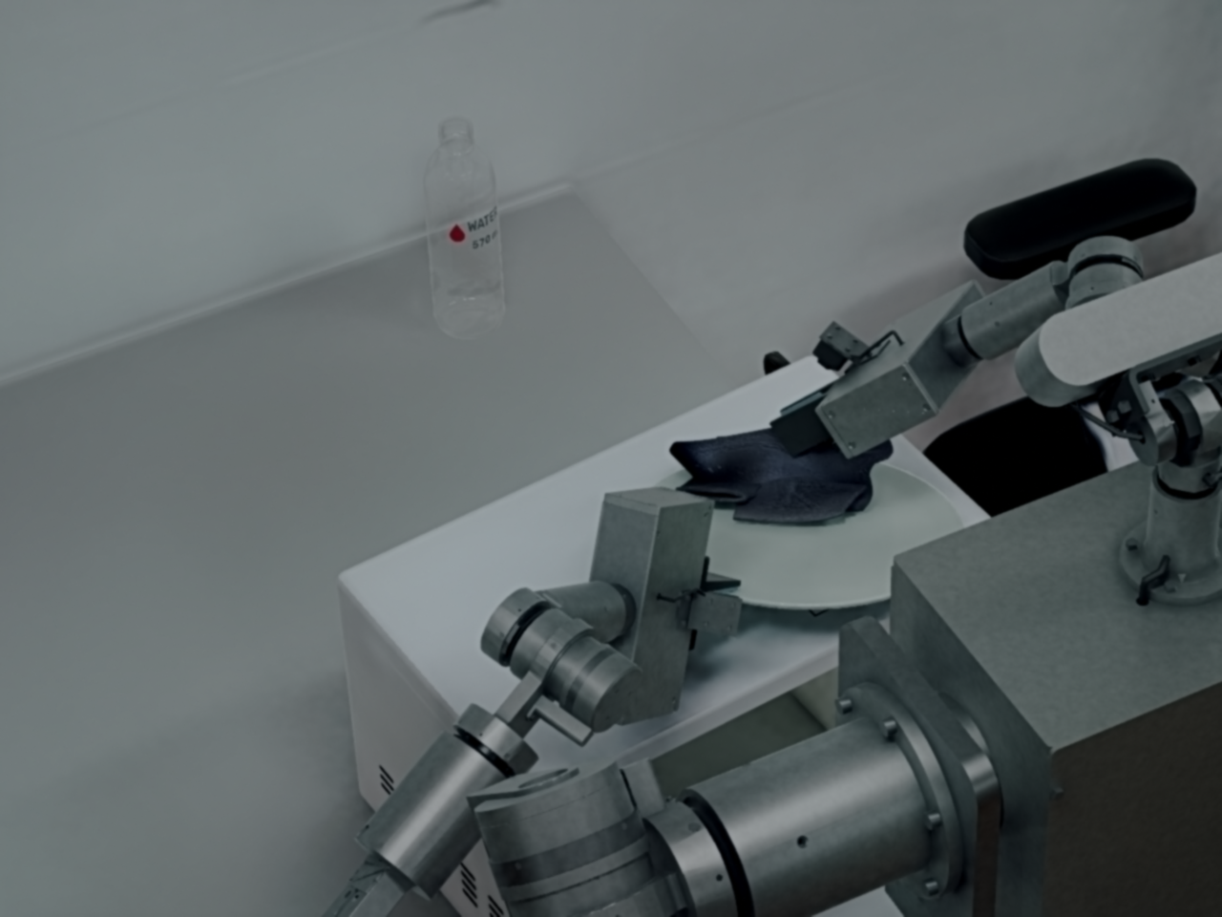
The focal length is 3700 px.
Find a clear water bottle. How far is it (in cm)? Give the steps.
Location: (472, 181)
Opposite edges: (427, 242), (500, 236)
Size in pixels = sqrt((500 - 427)**2 + (242 - 236)**2) = 73 px
Real size ~ 6.4 cm
Distance = focal length * real size / size in pixels = 3700 * 6.4 / 73 = 324.4 cm
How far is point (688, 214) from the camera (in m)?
3.59
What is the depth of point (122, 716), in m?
3.00
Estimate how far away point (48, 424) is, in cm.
326.8
